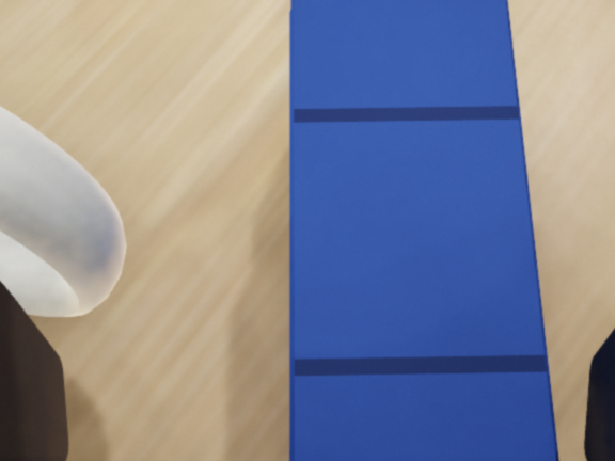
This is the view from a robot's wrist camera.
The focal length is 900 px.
**Would you say point x=263, y=110 or point x=418, y=347 is farther from the camera?**
point x=263, y=110

**Need to know the nearer one: point x=446, y=274 or point x=154, y=308.**
point x=446, y=274

**i need the depth for point x=504, y=144
[cm]**
11.0

**What is the depth value of point x=155, y=431? [cm]**
15.5

**What distance is point x=562, y=145 from the camera at? [cm]**
17.4

**Next, the distance between point x=504, y=144 and point x=263, y=110. [cm]**
7.7

